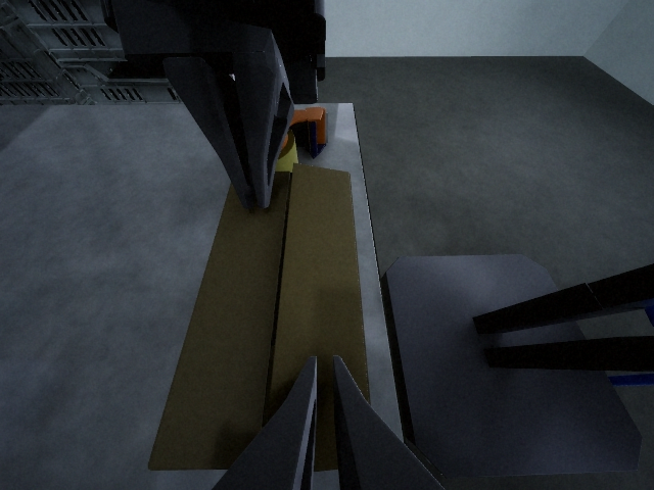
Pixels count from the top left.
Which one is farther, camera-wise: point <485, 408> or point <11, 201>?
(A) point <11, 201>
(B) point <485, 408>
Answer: (B) point <485, 408>
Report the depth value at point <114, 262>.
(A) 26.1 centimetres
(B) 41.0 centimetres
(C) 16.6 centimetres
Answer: (A) 26.1 centimetres
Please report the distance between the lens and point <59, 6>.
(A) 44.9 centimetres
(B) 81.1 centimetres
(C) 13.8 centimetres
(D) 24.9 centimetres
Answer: (A) 44.9 centimetres
